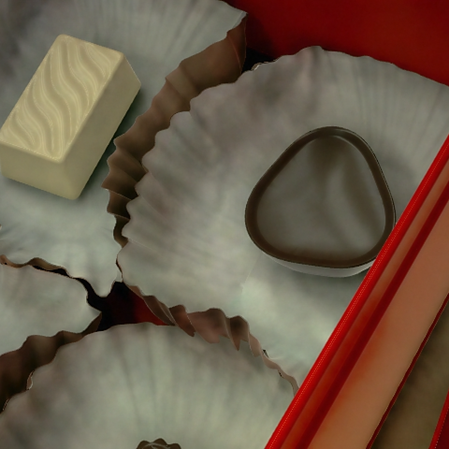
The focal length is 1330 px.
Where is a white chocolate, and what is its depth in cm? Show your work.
Location: (48, 155)
Edges: (27, 184), (105, 46)
Span in the image = sqrt((105 - 27)**2 + (184 - 46)**2) = 159 px
True span ~ 3.7 cm
Depth = focal length * true span / span in the image = 1330 * 3.7 / 159 = 30.9 cm
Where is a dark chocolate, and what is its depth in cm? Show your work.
Location: (287, 211)
Edges: (288, 267), (363, 140)
Span in the image = sqrt((363 - 288)**2 + (267 - 140)**2) = 147 px
True span ~ 3.4 cm
Depth = focal length * true span / span in the image = 1330 * 3.4 / 147 = 30.8 cm
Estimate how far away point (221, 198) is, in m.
0.307
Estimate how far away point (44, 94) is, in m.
0.310
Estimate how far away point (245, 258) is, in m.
0.304
